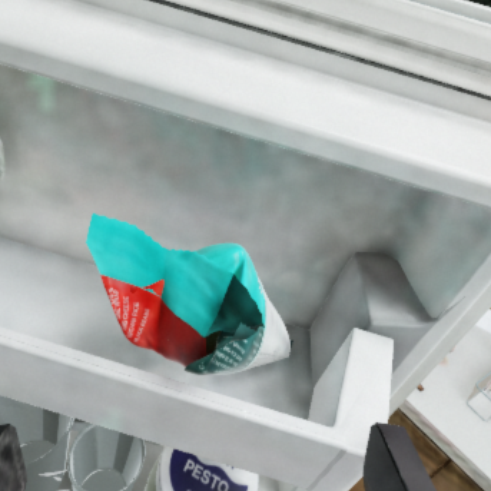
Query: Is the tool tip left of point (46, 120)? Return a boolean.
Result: false
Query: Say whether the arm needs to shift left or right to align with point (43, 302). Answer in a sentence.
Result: Relative to my fingers, point (43, 302) is on my left.
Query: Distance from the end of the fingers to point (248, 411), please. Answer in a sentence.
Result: Point (248, 411) sits 63 mm from the gripper's fingertips.
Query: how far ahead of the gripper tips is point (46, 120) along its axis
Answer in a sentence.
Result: Moving straight along its axis, the tool tip reaches the level of point (46, 120) after 161 mm.
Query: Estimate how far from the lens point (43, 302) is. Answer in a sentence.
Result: In camera coordinates, point (43, 302) has a depth of 253 mm.
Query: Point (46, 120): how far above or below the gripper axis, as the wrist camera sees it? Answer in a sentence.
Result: The up/down move of the end effector in its own frame that lines it up with point (46, 120) is 59 mm up.
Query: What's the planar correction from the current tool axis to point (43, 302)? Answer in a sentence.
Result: In the gripper's own frame, pointing the fingers straight at point (43, 302) calls for a shift of 113 mm left and 58 mm down.
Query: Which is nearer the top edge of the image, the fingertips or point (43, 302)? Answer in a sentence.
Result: Point (43, 302) is closer to the top edge than the fingertips.
